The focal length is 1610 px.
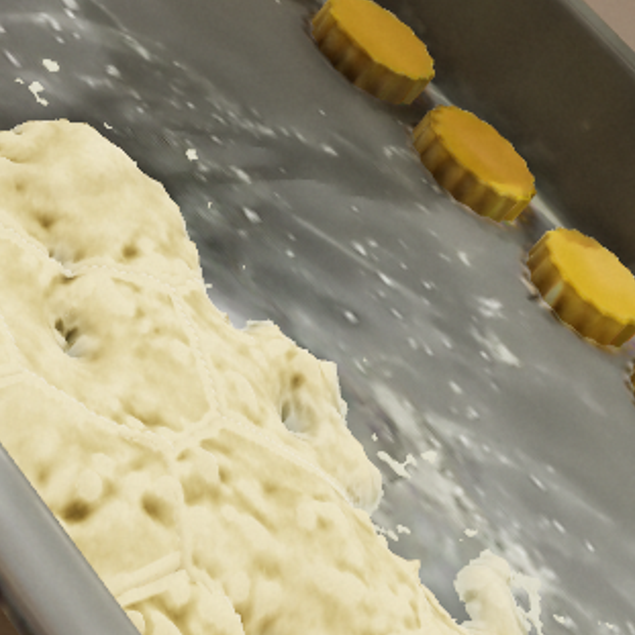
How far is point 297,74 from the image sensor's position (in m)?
0.433

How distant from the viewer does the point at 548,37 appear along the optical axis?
1.526 feet

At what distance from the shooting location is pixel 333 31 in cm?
44.8

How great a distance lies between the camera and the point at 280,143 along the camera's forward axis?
1.321 feet

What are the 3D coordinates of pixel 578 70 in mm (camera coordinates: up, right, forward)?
(72, 76, 461)

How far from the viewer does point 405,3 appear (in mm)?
484

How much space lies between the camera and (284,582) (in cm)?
28.1

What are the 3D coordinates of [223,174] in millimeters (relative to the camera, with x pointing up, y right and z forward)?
(33, -22, 378)

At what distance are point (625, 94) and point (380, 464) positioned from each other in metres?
0.170

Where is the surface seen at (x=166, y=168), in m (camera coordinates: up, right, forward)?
(0.034, -0.034, 0.366)

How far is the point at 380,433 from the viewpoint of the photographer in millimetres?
343

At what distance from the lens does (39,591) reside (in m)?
0.199

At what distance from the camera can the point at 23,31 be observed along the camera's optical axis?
1.216 feet
